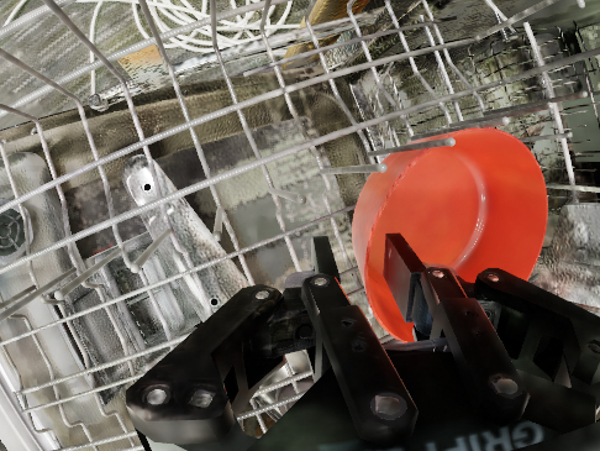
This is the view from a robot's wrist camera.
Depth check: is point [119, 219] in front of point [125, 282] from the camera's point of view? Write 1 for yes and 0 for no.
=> 1
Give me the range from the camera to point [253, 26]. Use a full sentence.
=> From the viewpoint of this photo, point [253, 26] is 28.6 inches away.
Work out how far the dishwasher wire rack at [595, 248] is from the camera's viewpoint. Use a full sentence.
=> Looking through the camera, the dishwasher wire rack at [595, 248] is about 8.5 inches away.
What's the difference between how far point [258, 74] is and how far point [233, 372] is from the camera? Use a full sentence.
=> Point [258, 74] sits deeper in the scene than point [233, 372], by 16.6 inches.
